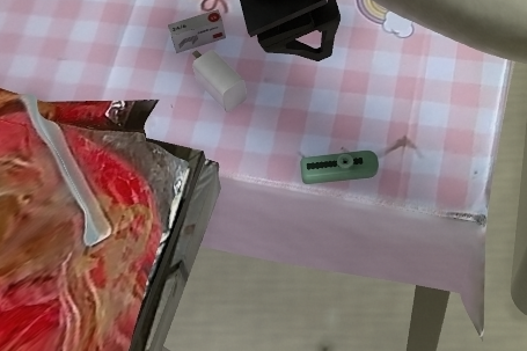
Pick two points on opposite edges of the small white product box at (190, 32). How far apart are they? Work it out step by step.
Physical span: about 5.3 cm
Edges: (171, 39), (223, 23)
Span in pixels = sqrt((223 - 171)^2 + (39 - 23)^2) = 54 px
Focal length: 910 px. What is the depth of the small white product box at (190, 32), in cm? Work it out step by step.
Depth = focal length * physical span / span in pixels = 910 * 5.3 / 54 = 89.3 cm
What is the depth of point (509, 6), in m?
0.389
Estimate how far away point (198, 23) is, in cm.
89.1
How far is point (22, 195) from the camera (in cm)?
78.4
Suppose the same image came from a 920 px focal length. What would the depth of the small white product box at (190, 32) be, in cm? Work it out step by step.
Depth = focal length * physical span / span in pixels = 920 * 5.3 / 54 = 90.3 cm
